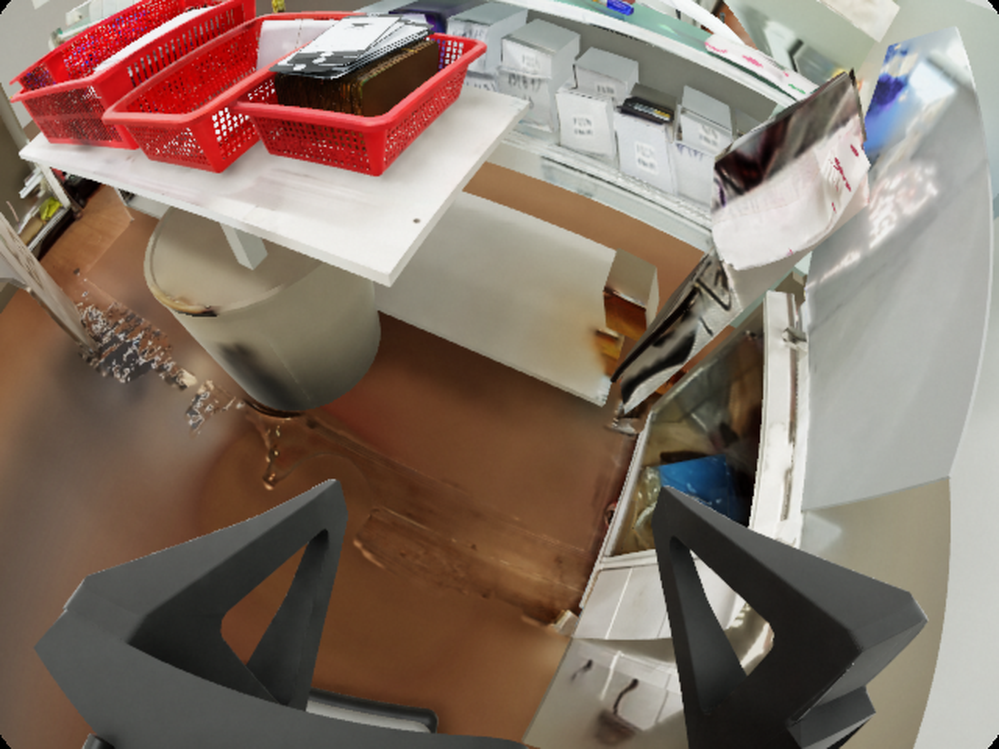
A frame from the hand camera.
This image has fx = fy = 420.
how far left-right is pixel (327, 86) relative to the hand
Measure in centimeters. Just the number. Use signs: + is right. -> -15.6
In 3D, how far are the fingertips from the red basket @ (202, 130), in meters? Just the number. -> 0.410
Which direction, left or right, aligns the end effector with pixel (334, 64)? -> left
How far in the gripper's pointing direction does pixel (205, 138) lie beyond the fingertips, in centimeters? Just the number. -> 25.9
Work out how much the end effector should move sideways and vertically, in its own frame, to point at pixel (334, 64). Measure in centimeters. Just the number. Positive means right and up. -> -14.6, 20.9
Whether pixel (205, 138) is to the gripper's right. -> no
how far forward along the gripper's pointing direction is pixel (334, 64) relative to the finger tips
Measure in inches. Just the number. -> 10.8
